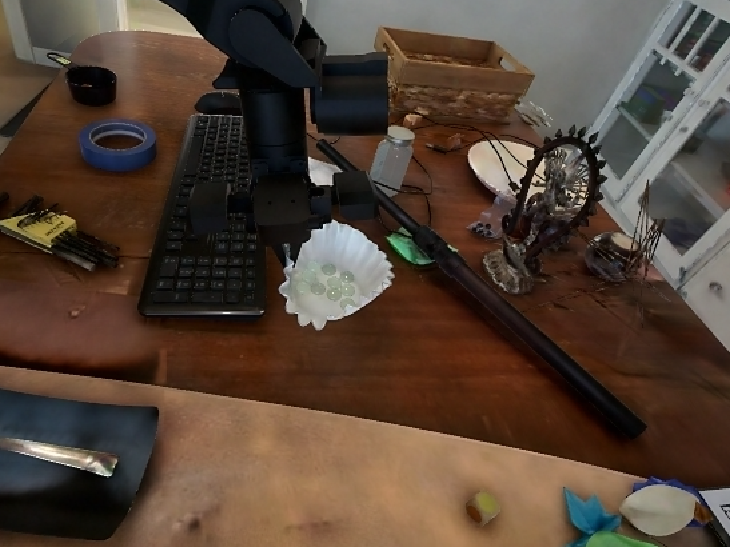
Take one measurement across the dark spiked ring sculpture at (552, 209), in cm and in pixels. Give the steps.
Real size ≈ 21.7 cm
Edge pixels: (515, 293), (583, 140)
Size in the image = sqrt((583 - 515)^2 + (293 - 140)^2) = 167 px
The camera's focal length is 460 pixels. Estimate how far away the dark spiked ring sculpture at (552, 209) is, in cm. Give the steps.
Distance from the camera = focal length * real size / size in the image = 460 * 21.7 / 167 = 59.8 cm
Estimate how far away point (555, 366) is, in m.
0.532
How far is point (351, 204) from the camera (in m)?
0.442
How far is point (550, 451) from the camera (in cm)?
47.7
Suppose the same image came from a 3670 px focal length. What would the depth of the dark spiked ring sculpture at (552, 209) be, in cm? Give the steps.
Distance from the camera = focal length * real size / size in the image = 3670 * 21.7 / 167 = 476.9 cm
